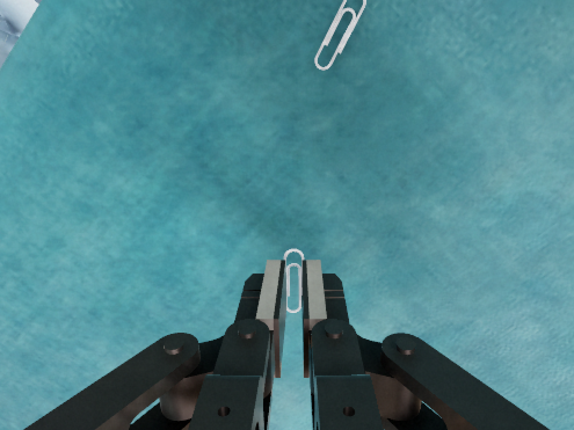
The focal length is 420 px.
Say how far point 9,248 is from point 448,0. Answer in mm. about 202mm
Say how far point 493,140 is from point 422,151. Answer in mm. about 26mm
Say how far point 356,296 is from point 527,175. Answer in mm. about 85mm
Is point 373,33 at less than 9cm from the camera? no
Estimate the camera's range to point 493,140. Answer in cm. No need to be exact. about 16cm
